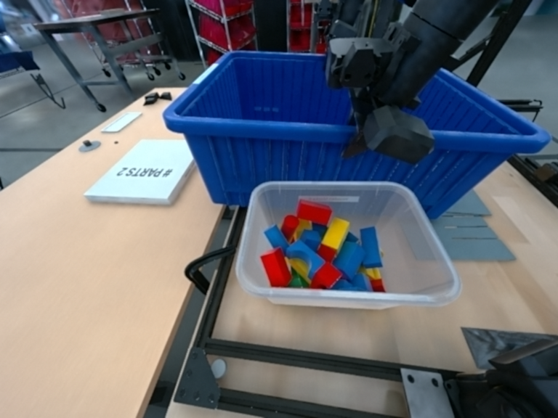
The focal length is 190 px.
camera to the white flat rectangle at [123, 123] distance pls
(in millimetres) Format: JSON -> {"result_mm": 883}
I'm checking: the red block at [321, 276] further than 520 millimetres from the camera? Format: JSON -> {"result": false}
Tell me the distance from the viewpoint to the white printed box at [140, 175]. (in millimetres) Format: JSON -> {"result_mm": 580}
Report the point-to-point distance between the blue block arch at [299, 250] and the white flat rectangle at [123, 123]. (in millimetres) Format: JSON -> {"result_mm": 1047}
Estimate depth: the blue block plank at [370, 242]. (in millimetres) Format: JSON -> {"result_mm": 342}
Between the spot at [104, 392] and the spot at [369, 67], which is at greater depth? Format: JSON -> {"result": "spot at [104, 392]"}
